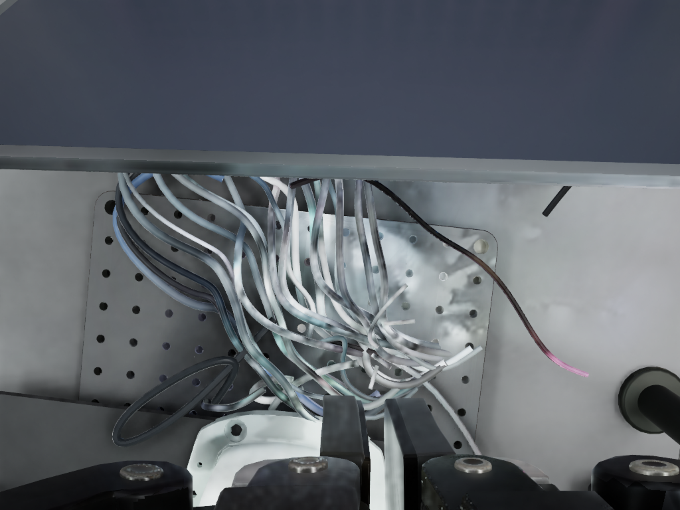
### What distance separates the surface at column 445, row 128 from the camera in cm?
24.6

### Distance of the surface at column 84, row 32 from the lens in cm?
31.3

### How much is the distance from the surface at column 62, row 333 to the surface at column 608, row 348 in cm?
42.7

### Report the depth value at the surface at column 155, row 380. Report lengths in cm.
55.6

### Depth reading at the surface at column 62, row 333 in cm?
57.2

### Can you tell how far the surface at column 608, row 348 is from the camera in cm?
55.8

